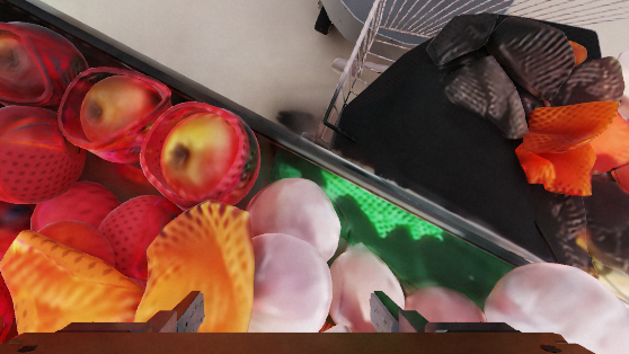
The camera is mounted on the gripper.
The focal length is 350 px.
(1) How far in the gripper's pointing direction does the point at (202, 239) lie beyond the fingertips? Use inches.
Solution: 1.7 inches
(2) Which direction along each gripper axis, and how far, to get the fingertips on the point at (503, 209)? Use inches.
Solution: right: 11.8 inches, then up: 0.9 inches, then forward: 12.0 inches
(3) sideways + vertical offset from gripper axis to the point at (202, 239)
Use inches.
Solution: left: 2.1 inches, then up: 1.1 inches
